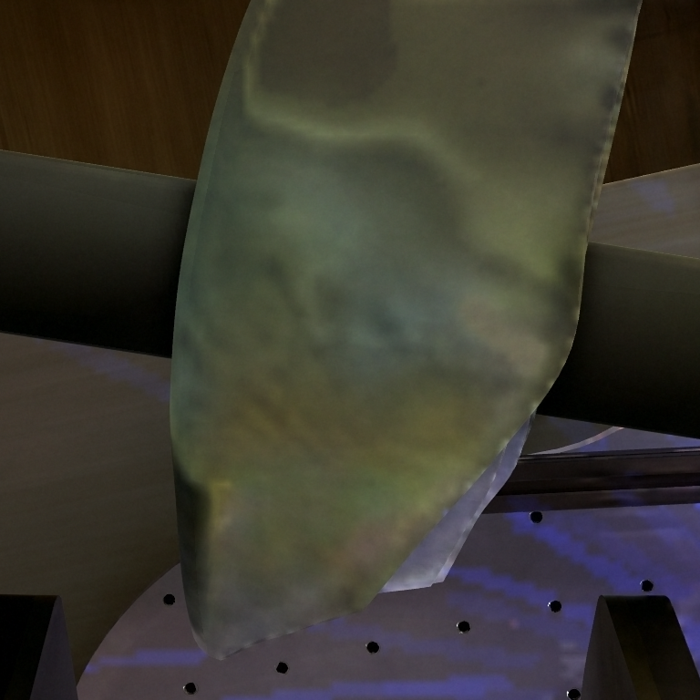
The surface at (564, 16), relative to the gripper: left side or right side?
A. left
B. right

B. right

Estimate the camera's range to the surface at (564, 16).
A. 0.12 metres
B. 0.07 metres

A. 0.12 metres

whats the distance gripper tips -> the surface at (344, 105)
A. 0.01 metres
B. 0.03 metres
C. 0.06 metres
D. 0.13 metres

C. 0.06 metres

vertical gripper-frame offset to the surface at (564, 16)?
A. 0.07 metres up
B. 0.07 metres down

A. 0.07 metres up

